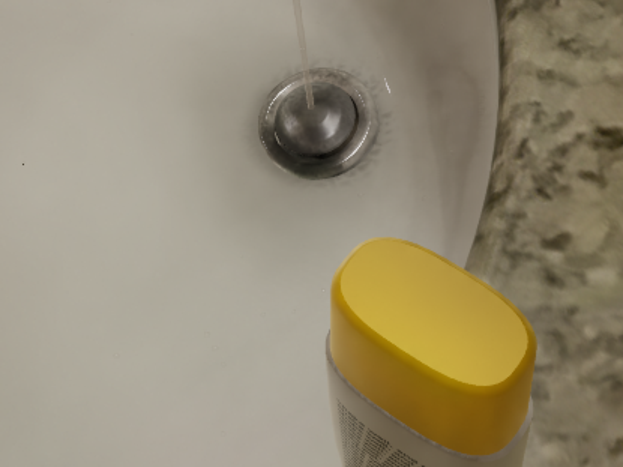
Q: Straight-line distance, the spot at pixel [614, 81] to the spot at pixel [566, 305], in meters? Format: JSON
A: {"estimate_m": 0.070}
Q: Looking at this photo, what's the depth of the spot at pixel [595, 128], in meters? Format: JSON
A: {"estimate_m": 0.336}
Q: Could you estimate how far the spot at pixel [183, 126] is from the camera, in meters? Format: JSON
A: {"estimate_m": 0.525}
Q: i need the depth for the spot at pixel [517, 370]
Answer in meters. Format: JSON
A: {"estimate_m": 0.185}
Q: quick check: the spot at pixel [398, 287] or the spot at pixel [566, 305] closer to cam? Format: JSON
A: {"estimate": "spot at pixel [398, 287]"}
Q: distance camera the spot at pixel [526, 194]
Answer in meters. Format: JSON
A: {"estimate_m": 0.328}
